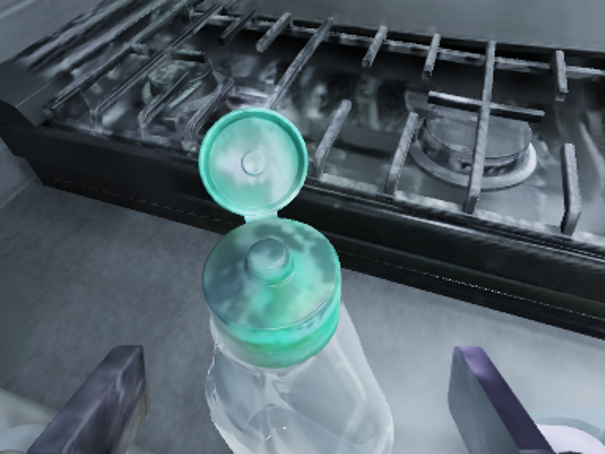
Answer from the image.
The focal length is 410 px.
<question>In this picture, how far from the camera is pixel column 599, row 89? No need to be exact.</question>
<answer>43 cm.</answer>
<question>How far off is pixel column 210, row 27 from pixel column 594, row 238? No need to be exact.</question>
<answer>52 cm.</answer>
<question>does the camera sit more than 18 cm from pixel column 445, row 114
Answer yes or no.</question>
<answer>Yes.</answer>
